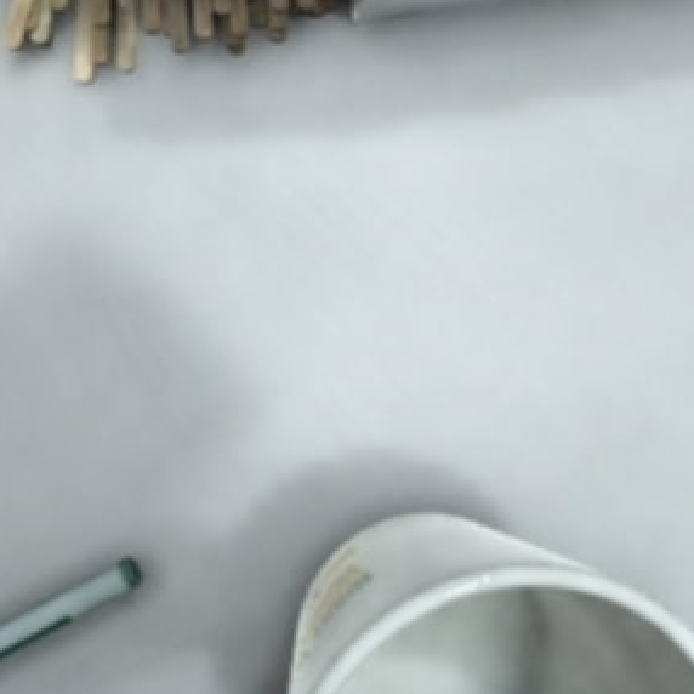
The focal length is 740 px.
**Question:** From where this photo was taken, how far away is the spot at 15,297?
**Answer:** roughly 21.2 cm

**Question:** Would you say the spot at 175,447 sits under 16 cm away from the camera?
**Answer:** no

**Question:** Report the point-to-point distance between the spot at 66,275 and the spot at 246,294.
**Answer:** roughly 5.3 cm

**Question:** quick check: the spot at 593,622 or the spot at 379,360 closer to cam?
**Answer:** the spot at 593,622

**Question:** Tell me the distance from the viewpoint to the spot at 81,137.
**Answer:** roughly 21.4 cm

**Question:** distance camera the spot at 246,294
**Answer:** roughly 22.1 cm

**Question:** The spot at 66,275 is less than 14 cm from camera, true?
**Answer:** no

